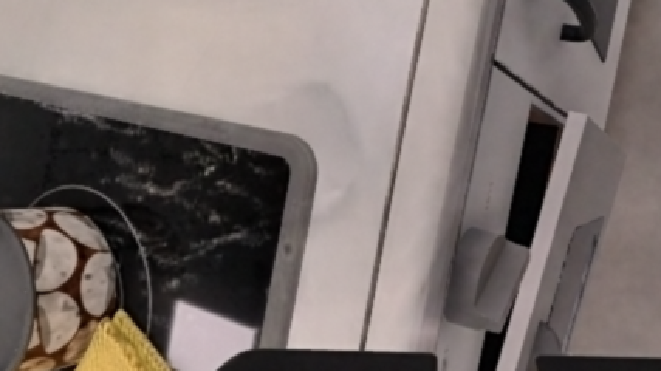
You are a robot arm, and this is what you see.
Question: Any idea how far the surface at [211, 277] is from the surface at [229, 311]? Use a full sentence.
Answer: The 3D distance between the surface at [211, 277] and the surface at [229, 311] comes to 0.014 meters.

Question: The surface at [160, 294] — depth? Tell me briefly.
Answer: The depth at the surface at [160, 294] is 0.223 meters.

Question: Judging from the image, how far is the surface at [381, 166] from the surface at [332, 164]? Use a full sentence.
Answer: The segment joining the surface at [381, 166] and the surface at [332, 164] has a length of 0.018 meters.

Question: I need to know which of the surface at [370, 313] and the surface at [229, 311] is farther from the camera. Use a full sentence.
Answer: Of the two, the surface at [370, 313] and the surface at [229, 311], the farther is the surface at [229, 311].

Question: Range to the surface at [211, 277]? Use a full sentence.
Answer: The camera is separated from the surface at [211, 277] by 0.210 meters.

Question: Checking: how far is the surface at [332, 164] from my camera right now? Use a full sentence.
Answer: Along the camera's viewing axis, the surface at [332, 164] is 0.188 meters out.

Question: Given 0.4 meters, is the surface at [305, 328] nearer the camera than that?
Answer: yes

